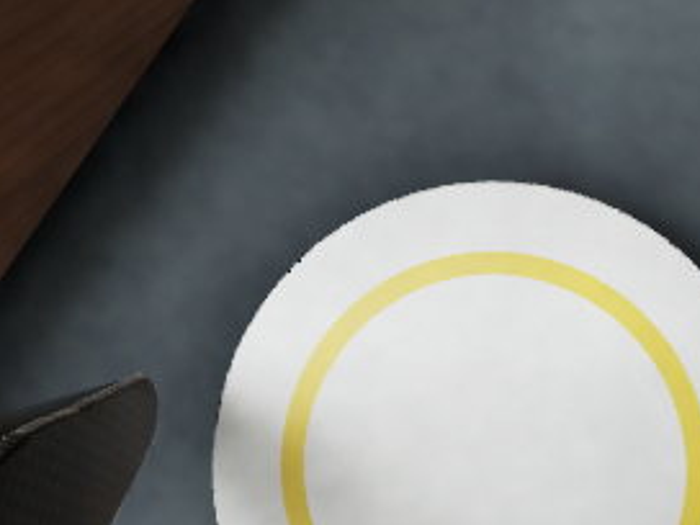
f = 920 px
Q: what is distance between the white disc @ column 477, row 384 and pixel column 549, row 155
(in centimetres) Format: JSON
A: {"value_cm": 3.8}
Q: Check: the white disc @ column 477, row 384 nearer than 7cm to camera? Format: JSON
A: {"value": false}
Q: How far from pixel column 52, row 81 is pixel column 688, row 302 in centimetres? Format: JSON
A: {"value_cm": 8.4}
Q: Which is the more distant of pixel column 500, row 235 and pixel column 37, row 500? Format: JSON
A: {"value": "pixel column 500, row 235"}
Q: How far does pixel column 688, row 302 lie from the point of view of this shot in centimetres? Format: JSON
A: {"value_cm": 11.2}
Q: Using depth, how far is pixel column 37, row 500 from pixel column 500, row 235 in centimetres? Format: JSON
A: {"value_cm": 6.1}
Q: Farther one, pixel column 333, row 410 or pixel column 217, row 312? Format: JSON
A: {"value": "pixel column 217, row 312"}
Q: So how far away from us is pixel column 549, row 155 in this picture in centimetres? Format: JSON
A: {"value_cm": 13.4}
